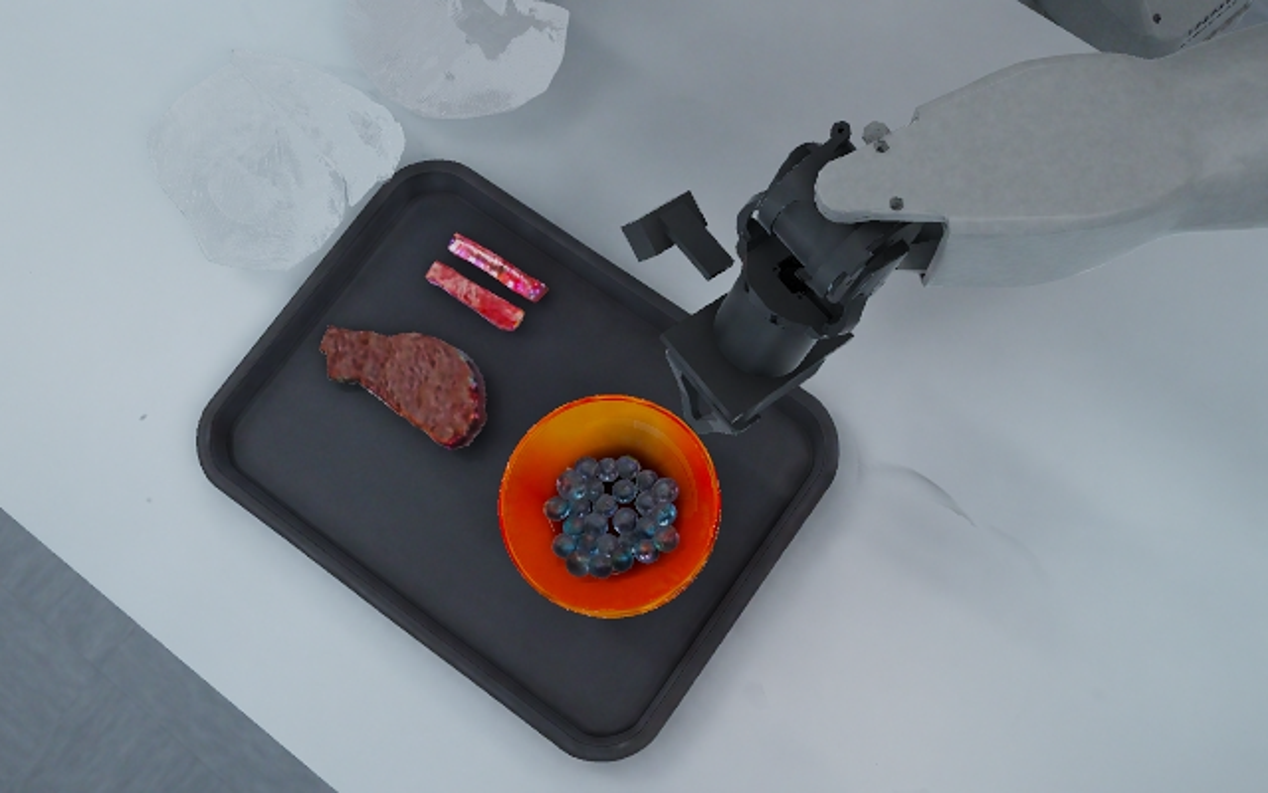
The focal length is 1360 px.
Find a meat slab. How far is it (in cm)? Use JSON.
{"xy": [403, 371], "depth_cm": 103.3}
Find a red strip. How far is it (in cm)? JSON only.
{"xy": [476, 300], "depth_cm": 104.3}
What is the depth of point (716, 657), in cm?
98.8
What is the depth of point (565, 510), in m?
0.966
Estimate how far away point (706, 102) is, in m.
1.086
